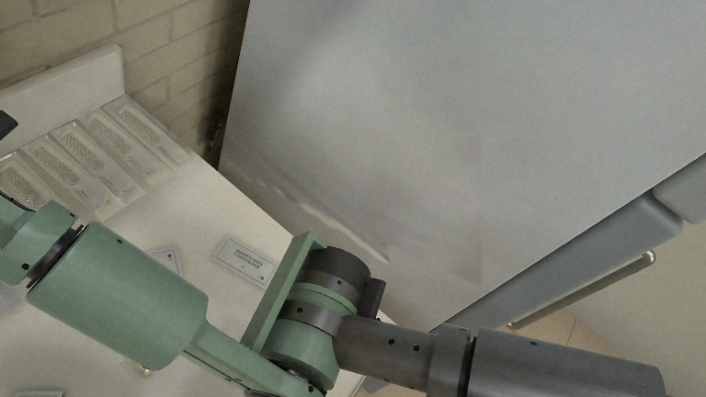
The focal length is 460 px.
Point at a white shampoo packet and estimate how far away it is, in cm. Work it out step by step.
Pixel: (259, 265)
Endpoints: (238, 273), (252, 248)
Span in pixels = sqrt((252 - 238)^2 + (273 - 248)^2) = 29 px
Real span ≈ 4.5 cm
Depth = focal length * real span / span in pixels = 460 * 4.5 / 29 = 71.4 cm
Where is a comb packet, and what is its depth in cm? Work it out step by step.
Pixel: (65, 135)
Endpoints: (62, 126), (135, 200)
Span in pixels = sqrt((135 - 62)^2 + (200 - 126)^2) = 104 px
Real span ≈ 16.3 cm
Depth = focal length * real span / span in pixels = 460 * 16.3 / 104 = 72.1 cm
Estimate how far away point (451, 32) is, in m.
0.609
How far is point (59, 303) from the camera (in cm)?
27.5
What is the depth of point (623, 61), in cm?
51.7
